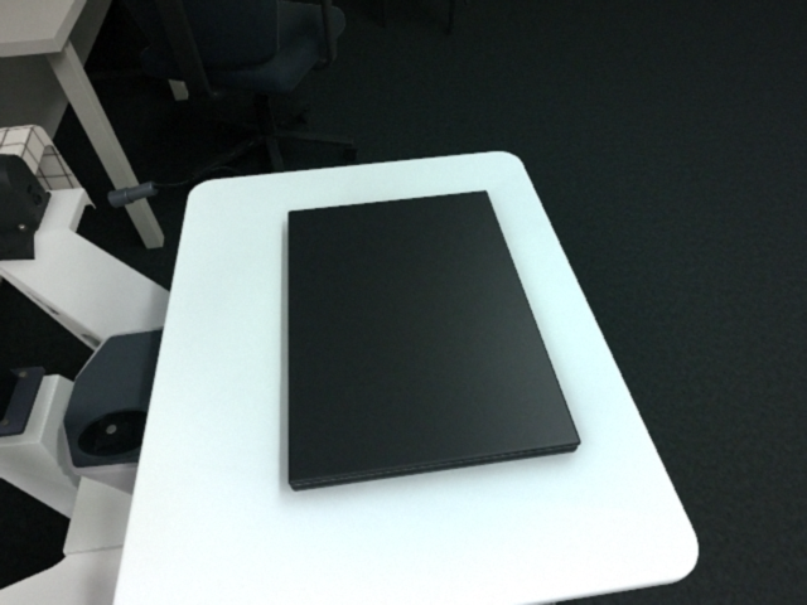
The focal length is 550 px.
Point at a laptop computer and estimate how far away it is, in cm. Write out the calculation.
Position in the image: (385, 392)
Edges: (287, 352), (534, 317)
Apparent span = sqrt((534 - 287)**2 + (352 - 317)**2) = 249 px
Actual span ~ 22.9 cm
Distance from the camera = focal length * actual span / apparent span = 550 * 22.9 / 249 = 50.6 cm
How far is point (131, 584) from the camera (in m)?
0.387
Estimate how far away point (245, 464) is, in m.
0.443
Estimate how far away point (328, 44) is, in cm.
162.9
